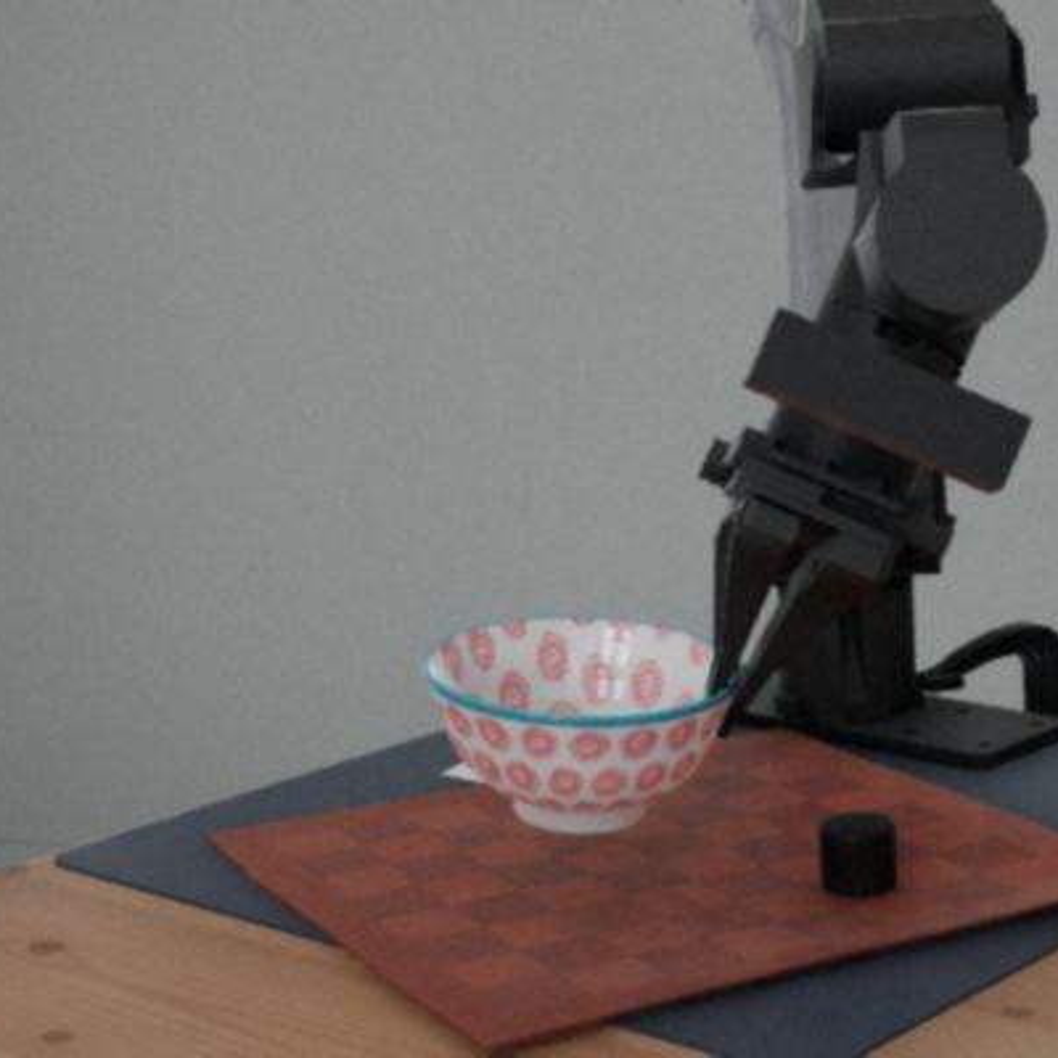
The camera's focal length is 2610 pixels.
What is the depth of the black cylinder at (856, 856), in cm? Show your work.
True size ≈ 3.3 cm
Edges: (856, 812), (856, 896)
Size in the image = 896 - 812 = 84 px
Depth = focal length × true size / size in the image = 2610 × 3.3 / 84 = 102.5 cm
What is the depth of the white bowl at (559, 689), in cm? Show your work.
True size ≈ 10.0 cm
Edges: (444, 724), (718, 724)
Size in the image = 718 - 444 = 274 px
Depth = focal length × true size / size in the image = 2610 × 10.0 / 274 = 95.3 cm
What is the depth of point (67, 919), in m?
0.992
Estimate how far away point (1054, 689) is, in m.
1.232
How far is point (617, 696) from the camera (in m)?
1.027
